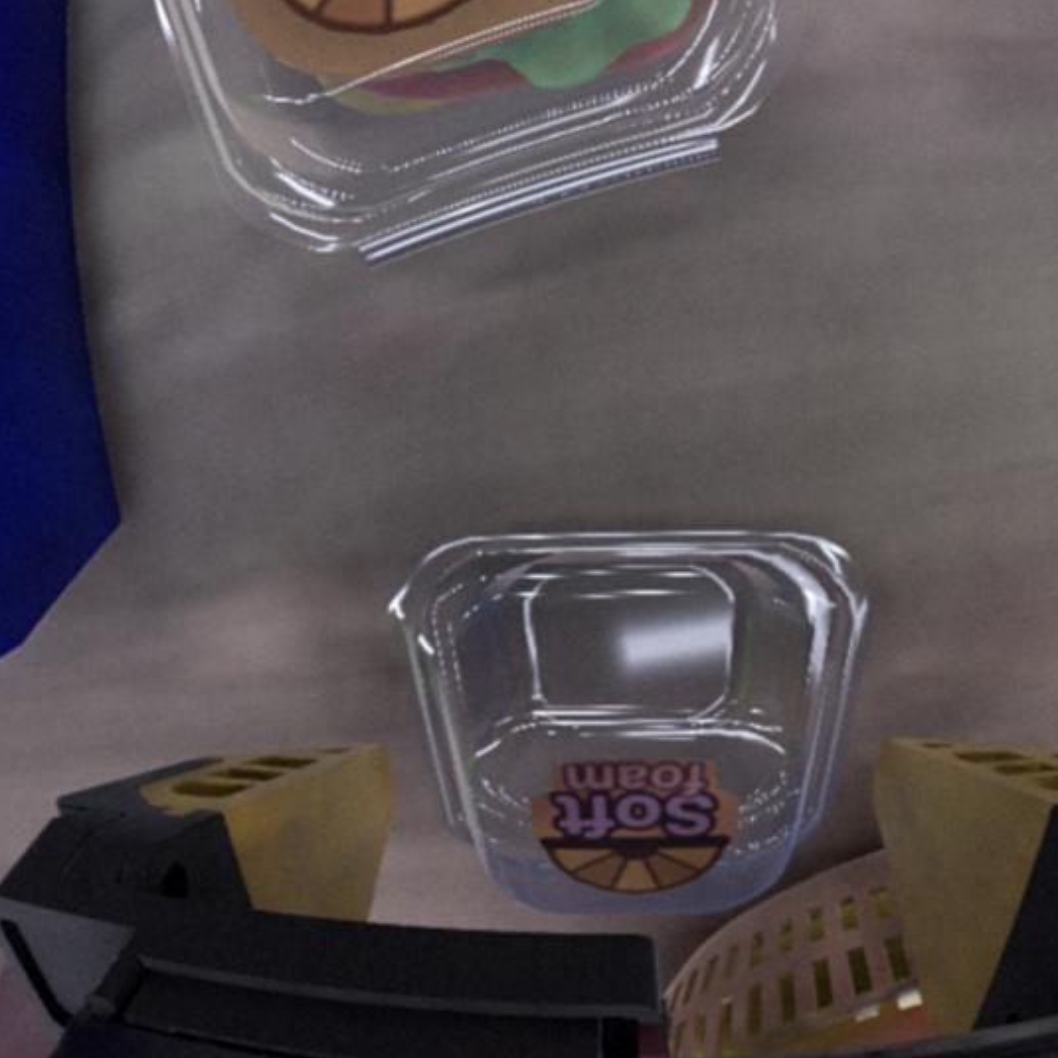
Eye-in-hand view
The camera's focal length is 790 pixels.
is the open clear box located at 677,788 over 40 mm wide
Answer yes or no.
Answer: Yes
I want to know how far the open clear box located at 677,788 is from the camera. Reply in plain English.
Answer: About 114 mm from the camera.
